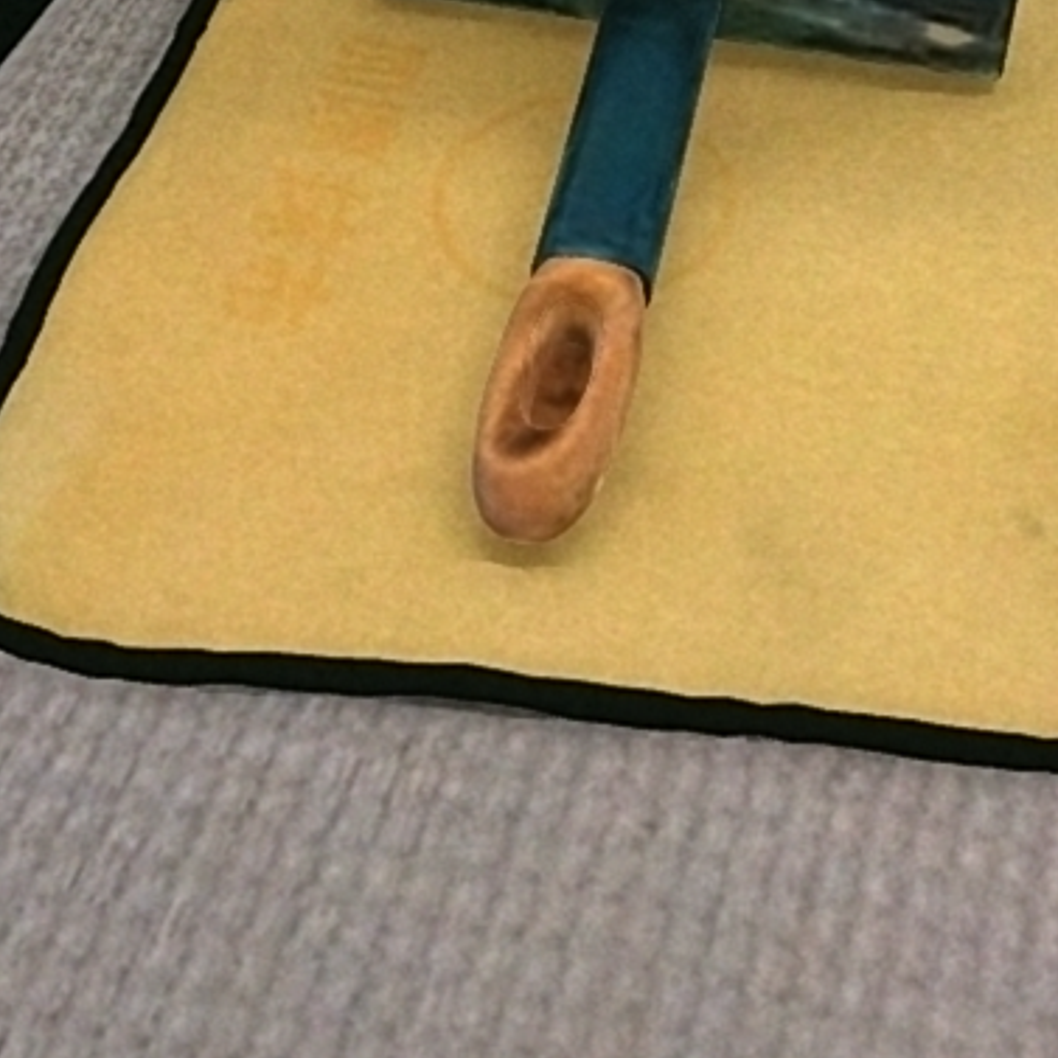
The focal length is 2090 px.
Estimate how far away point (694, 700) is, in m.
0.398
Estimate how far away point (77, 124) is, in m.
0.508
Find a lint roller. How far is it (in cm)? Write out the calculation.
Pixel: (593, 276)
Edges: (539, 236), (656, 272)
Size in pixels = √((656 - 539)² + (272 - 236)²) = 122 px
Actual size ≈ 2.7 cm
Depth = focal length · actual size / size in pixels = 2090 · 2.7 / 122 = 46.3 cm
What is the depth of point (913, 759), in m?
0.396
